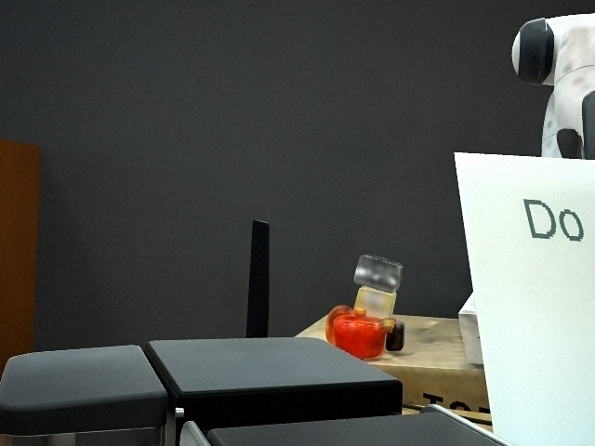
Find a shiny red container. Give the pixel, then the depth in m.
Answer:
[340, 321], 1.586 m

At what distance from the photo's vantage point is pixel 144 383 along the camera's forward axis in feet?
1.085

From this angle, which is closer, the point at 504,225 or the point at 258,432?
the point at 258,432

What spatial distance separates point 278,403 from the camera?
33.0cm

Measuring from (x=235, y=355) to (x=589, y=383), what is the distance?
0.806 ft

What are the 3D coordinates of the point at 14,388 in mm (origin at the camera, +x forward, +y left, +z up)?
(323, 135, -79)

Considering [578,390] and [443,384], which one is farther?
[443,384]

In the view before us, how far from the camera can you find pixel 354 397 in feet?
1.129

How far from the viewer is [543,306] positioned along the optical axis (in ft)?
1.600

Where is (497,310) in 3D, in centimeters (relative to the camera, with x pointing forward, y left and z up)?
(48.3, -14.2, -6.2)

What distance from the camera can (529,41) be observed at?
1.040 meters

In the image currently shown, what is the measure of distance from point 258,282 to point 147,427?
5.748 feet

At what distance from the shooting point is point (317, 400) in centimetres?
33.7

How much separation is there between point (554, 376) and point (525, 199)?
142mm

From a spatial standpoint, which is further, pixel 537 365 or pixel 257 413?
pixel 537 365

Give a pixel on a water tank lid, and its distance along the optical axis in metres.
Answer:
(135, 395), 0.311 metres

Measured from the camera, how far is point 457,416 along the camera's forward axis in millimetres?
305

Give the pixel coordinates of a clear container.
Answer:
[370,271]

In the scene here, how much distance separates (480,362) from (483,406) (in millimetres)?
100

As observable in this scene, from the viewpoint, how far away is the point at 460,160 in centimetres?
54.7
